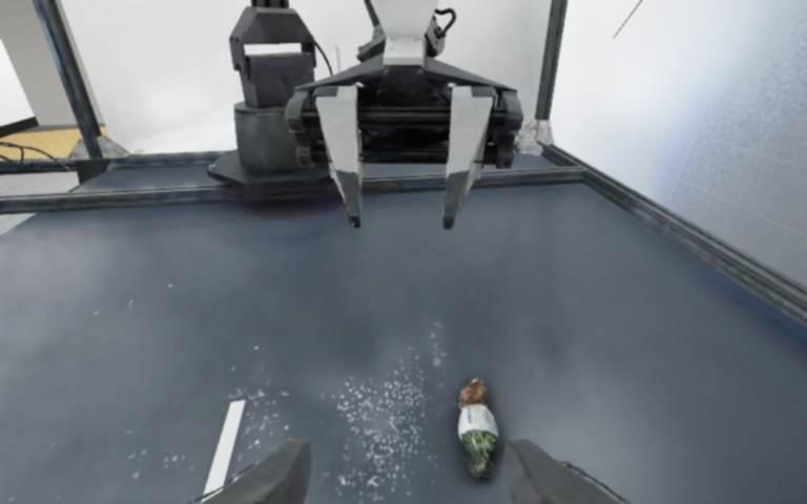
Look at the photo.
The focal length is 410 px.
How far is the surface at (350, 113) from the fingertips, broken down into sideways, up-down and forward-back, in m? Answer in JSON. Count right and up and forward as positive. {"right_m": -0.033, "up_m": 0.074, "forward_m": 0.183}
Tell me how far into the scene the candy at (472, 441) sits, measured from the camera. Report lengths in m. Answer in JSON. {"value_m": 0.218}
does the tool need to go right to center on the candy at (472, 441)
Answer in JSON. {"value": true}
